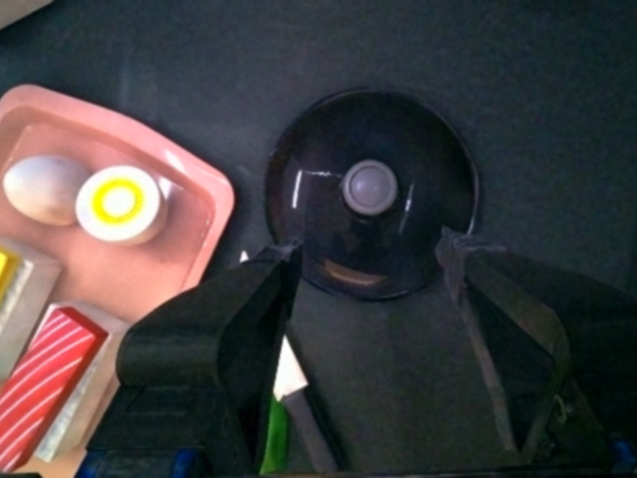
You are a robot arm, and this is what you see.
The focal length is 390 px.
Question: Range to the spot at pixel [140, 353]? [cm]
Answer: 7.7 cm.

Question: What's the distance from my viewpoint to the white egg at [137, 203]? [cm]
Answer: 19.9 cm.

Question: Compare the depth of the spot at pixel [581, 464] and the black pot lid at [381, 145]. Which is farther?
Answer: The black pot lid at [381, 145].

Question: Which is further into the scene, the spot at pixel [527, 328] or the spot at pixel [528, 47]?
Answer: The spot at pixel [528, 47].

